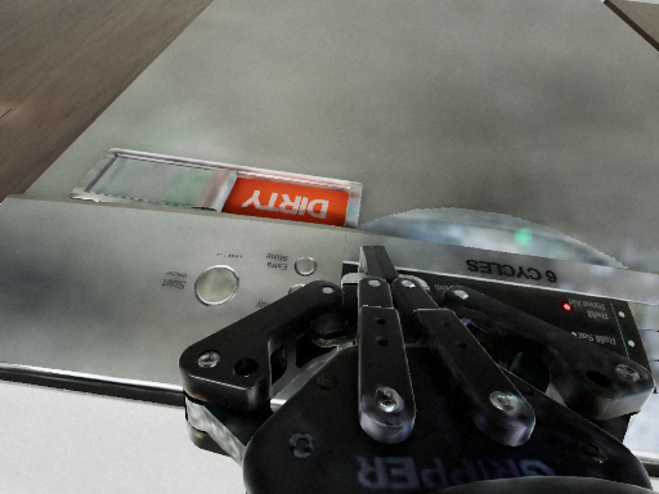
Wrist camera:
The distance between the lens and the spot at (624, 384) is 8.4 centimeters.
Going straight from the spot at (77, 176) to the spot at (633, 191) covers 40.3 centimeters.
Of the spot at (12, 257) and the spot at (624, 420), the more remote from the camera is the spot at (12, 257).
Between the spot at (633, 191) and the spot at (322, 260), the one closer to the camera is the spot at (322, 260).
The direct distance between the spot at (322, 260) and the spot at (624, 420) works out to 12.5 centimeters.
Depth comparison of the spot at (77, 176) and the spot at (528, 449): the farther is the spot at (77, 176).
